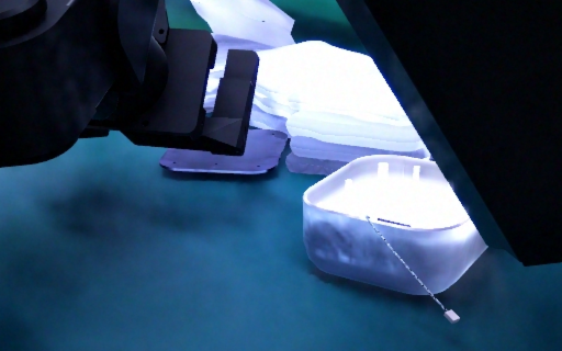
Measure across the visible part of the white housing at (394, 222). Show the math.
Physical span ≈ 9.8 cm
Endpoints: (308, 188), (478, 256)
Apparent span = √((478 - 308)² + (256 - 188)²) = 183 px
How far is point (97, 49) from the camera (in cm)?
42.6
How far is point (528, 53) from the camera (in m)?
0.206
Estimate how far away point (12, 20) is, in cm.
37.3
